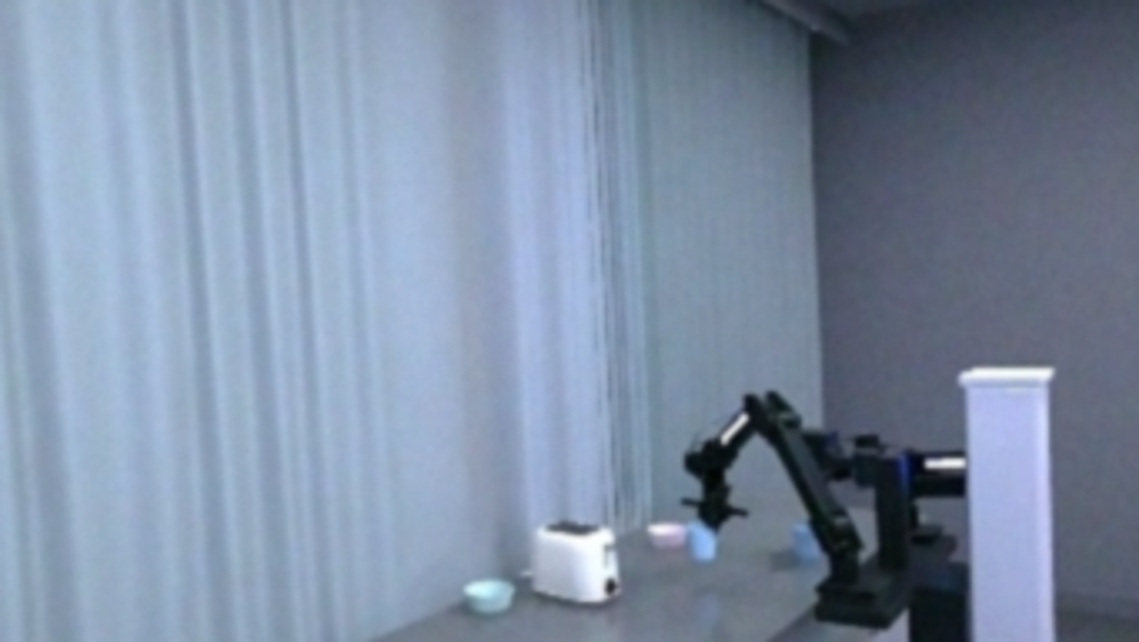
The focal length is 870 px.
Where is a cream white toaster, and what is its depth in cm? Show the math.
Position in the image: (566, 553)
Edge pixels: (531, 565), (617, 565)
Size in the image = 617 − 531 = 86 px
True size ≈ 21.5 cm
Distance = focal length × true size / size in the image = 870 × 21.5 / 86 = 217.5 cm
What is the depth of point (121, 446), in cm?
160.7
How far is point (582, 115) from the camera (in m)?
2.677
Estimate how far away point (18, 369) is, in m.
1.485
